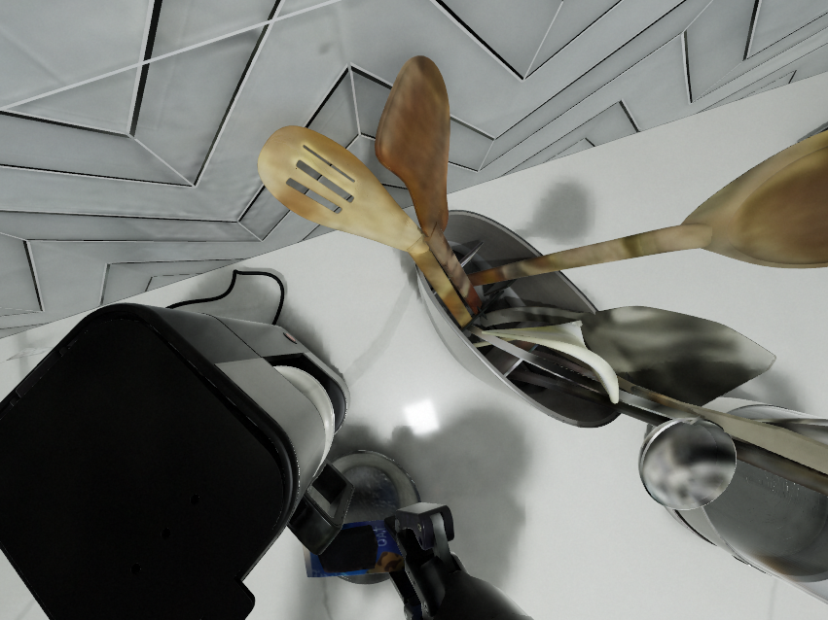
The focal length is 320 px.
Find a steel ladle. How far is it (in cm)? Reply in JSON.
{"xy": [692, 458], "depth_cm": 20.8}
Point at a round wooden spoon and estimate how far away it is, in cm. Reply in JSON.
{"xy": [779, 212], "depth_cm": 18.1}
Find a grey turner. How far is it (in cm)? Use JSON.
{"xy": [664, 336], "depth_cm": 24.6}
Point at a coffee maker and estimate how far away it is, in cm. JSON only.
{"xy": [97, 435], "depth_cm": 17.2}
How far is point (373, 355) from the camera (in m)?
0.419
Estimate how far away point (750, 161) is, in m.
0.441
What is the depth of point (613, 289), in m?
0.418
